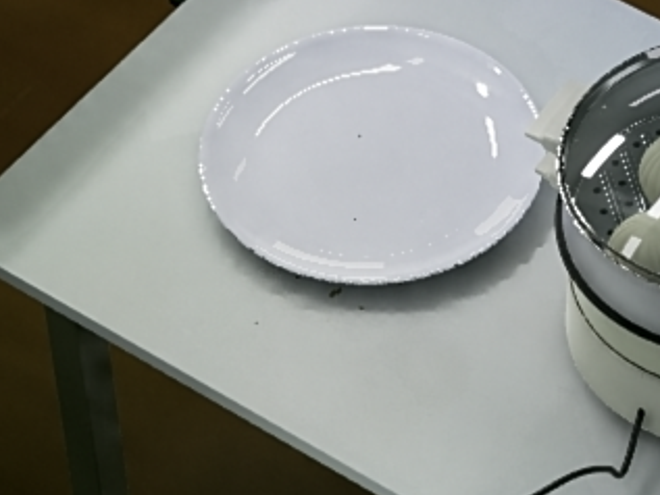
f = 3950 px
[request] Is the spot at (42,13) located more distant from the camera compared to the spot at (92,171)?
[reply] yes
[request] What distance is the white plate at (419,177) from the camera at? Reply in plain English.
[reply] I'd estimate 3.56m.
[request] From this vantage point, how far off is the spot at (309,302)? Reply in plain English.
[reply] Around 3.48m.
